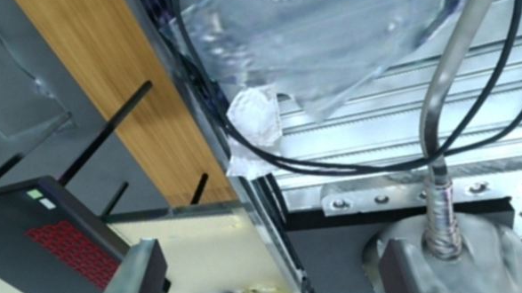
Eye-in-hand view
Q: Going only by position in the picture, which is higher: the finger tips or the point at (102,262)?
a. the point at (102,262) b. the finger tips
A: b
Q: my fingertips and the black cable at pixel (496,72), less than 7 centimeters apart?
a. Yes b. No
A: b
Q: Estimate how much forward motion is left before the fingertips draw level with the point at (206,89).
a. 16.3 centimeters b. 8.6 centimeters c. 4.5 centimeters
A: a
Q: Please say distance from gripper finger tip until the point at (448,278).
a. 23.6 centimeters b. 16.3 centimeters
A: a
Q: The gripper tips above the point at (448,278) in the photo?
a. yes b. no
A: a
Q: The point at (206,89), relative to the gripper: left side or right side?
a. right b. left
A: b
